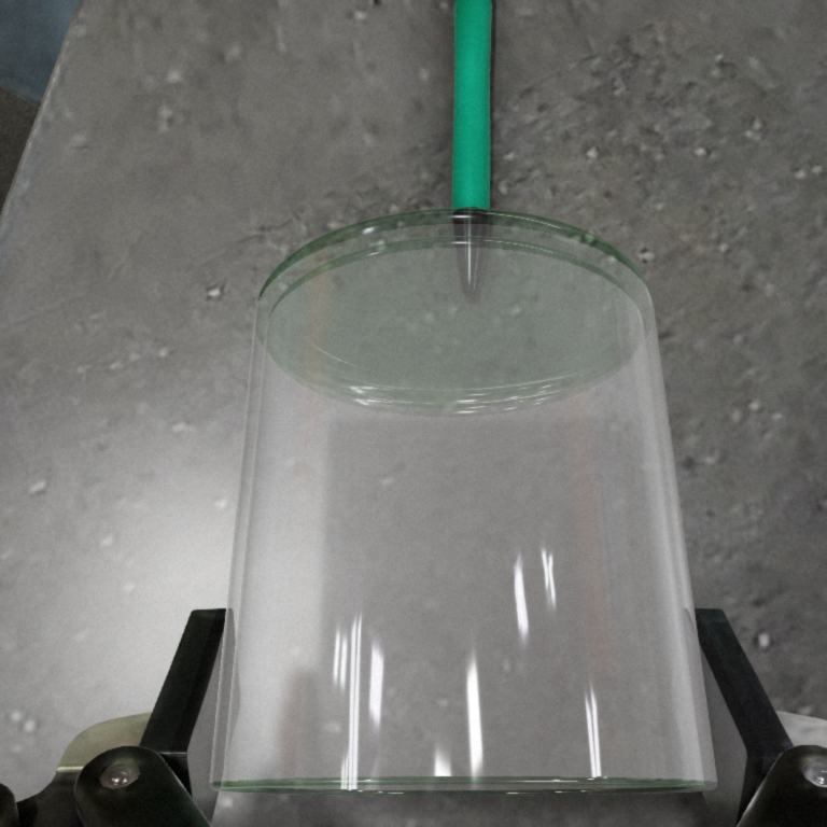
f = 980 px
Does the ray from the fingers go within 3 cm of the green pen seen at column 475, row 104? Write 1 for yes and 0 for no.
0
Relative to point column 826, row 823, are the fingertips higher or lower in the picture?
higher
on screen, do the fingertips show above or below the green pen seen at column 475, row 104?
below
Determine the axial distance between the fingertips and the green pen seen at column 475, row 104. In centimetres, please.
11.7 cm
